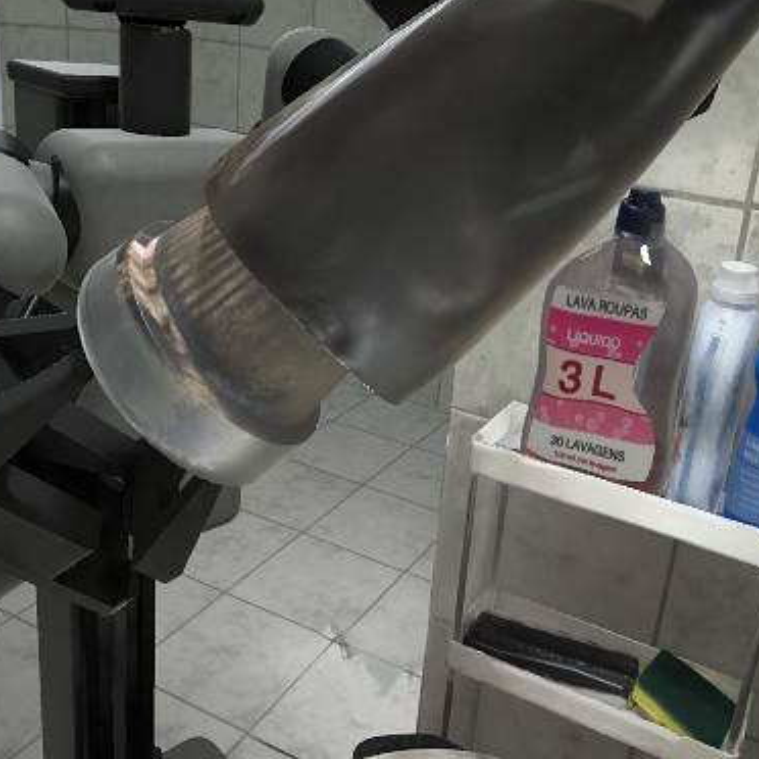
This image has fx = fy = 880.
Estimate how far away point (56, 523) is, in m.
0.312
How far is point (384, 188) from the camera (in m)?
0.244
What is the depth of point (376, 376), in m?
0.265
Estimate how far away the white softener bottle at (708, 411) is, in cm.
88.0
